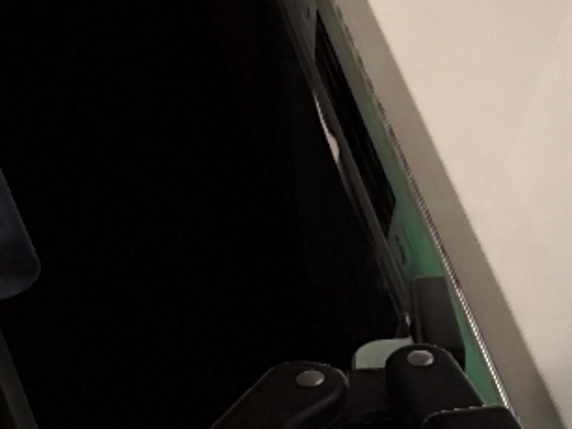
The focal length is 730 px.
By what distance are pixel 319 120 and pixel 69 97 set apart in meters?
0.987

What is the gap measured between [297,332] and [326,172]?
0.655 metres

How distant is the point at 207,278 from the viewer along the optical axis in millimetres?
1177

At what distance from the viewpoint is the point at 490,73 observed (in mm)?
267

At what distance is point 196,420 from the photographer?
1066mm

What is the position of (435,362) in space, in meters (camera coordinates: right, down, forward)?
(0.024, 0.024, 0.115)

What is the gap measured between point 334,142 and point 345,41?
0.101 m

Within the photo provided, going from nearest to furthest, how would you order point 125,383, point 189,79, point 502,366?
point 502,366 < point 125,383 < point 189,79

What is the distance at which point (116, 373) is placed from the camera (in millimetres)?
1109

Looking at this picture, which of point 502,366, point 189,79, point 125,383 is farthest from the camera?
point 189,79

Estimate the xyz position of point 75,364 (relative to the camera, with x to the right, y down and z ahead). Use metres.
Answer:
(-0.317, 0.229, 1.120)

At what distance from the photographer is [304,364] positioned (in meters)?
0.118

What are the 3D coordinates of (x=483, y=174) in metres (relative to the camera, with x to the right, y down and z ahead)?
(0.068, -0.014, 0.246)

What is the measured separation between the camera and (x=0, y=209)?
381 mm

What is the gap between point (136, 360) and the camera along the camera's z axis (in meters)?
1.117

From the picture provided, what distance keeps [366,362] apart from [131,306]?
42.12 inches

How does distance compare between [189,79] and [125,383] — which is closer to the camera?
[125,383]

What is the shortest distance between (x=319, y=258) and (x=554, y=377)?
46.2 cm

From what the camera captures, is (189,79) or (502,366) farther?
(189,79)

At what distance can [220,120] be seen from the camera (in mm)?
1327

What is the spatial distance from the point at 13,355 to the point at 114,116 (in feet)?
1.486

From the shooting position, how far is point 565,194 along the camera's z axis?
241 mm
